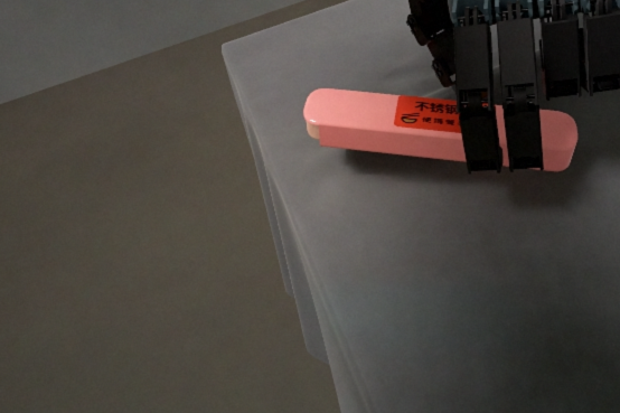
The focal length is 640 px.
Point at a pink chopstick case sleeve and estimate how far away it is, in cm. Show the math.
Pixel: (356, 119)
Edges: (383, 153), (389, 94)
Span in the image = sqrt((389 - 383)**2 + (153 - 94)**2) = 59 px
Real span ~ 4.5 cm
Depth = focal length * real span / span in the image = 640 * 4.5 / 59 = 48.8 cm
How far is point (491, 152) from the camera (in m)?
0.40
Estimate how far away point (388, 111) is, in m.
0.46
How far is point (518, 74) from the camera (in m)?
0.37
